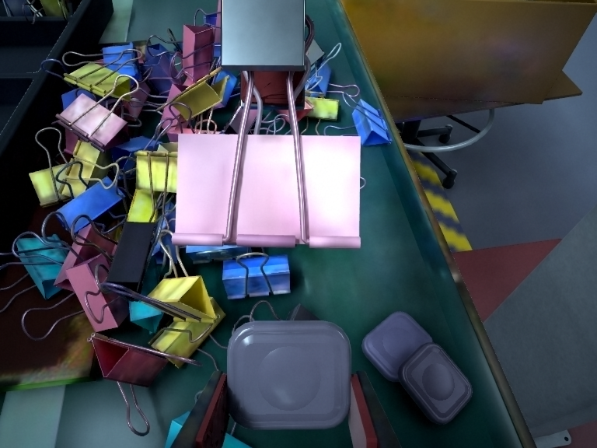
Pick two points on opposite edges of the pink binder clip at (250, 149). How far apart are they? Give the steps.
Real span ≈ 5.2 cm
Opposite edges: (178, 148), (360, 152)
Span in the image = √((360 − 178)² + (152 − 148)²) = 182 px
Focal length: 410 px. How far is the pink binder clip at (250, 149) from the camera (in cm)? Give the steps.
Distance from the camera = focal length × real span ÷ span in the image = 410 × 5.2 ÷ 182 = 11.7 cm
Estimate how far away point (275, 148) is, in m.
0.116
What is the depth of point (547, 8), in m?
0.817
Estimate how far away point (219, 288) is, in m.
0.345
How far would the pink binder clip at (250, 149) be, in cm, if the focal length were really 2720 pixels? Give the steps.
Distance from the camera = focal length × real span ÷ span in the image = 2720 × 5.2 ÷ 182 = 77.7 cm
